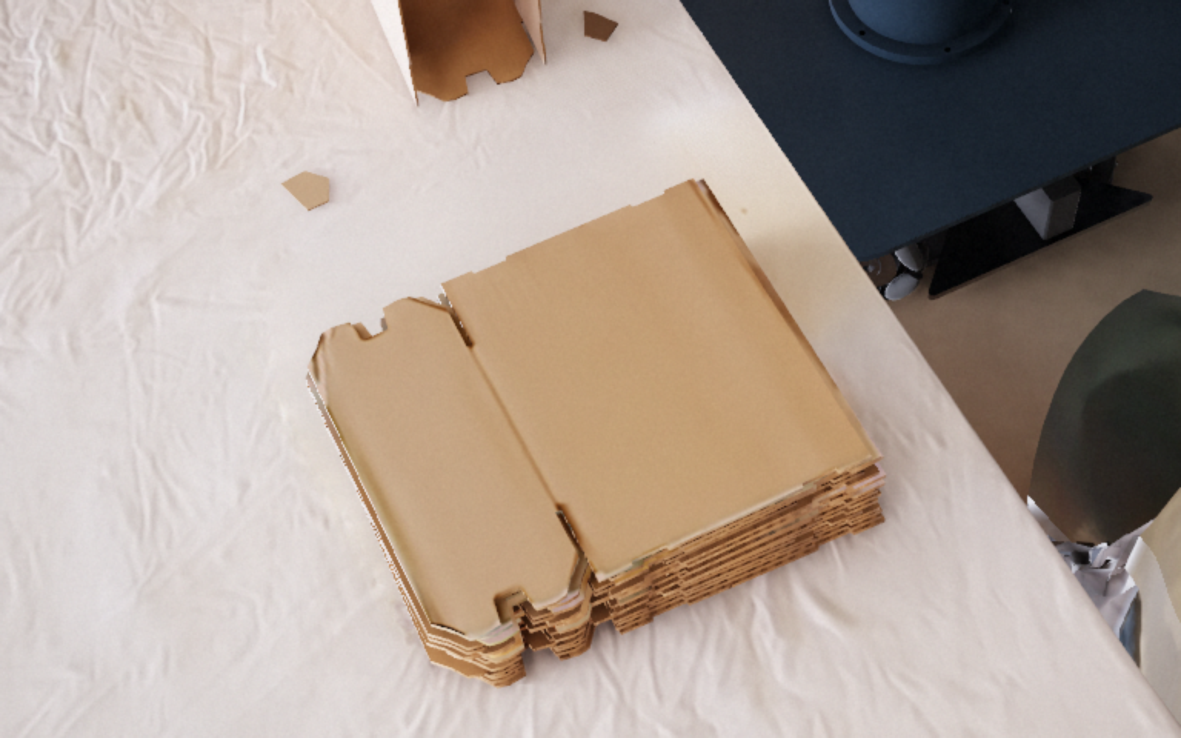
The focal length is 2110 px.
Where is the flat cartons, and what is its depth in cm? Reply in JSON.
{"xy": [692, 360], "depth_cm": 133.4}
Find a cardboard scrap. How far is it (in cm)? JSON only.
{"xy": [308, 189], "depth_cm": 151.5}
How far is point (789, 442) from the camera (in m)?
1.30
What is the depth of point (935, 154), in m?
2.06
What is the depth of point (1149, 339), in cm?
185.9
